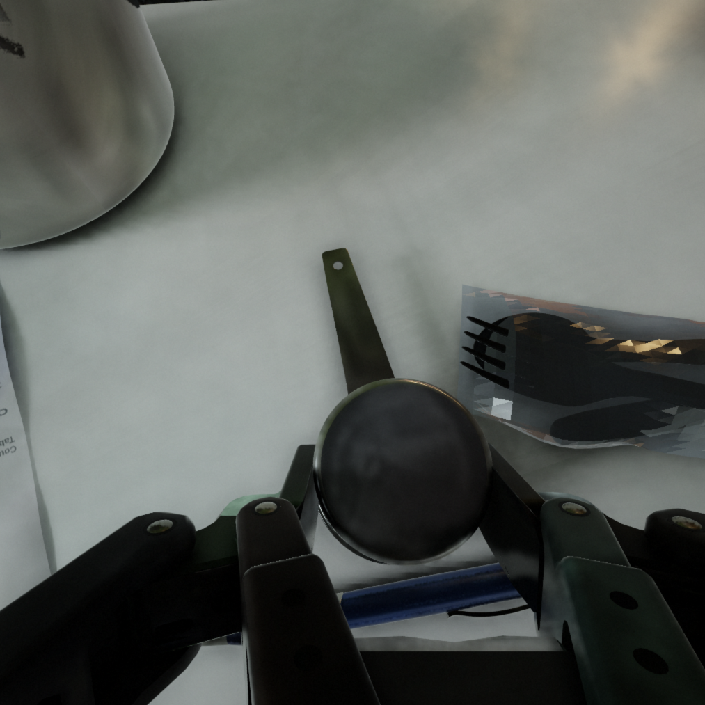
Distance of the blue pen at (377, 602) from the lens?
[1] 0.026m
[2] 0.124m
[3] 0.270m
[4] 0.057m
[2]
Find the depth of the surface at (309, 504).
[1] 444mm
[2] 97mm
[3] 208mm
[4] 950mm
[2]
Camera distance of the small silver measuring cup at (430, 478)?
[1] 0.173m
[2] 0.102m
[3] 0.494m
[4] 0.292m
[2]
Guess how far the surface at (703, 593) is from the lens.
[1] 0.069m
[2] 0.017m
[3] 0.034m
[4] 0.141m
[1]
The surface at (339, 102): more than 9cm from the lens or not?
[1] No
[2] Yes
[2]
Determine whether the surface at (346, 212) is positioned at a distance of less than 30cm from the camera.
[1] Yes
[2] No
[1]
